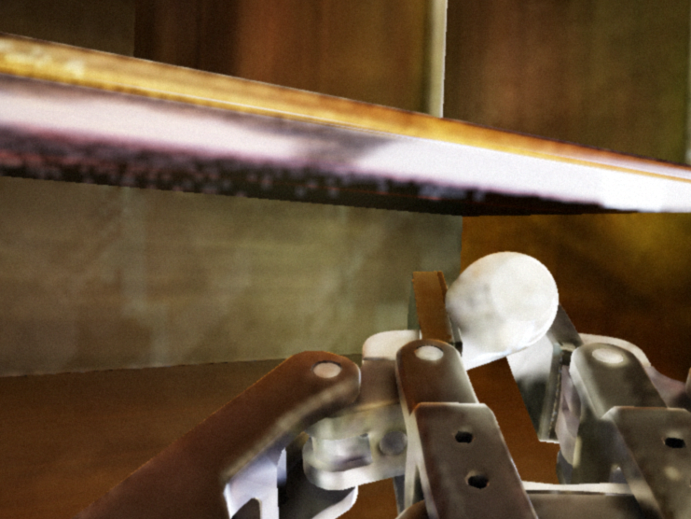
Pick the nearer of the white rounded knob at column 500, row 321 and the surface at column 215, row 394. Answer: The white rounded knob at column 500, row 321 is the nearer one.
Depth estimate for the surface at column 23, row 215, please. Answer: That's 34.7cm.
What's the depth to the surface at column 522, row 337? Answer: Maybe 12.6cm.
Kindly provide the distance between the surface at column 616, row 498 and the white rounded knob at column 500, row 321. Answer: Roughly 3.7cm in a straight line.
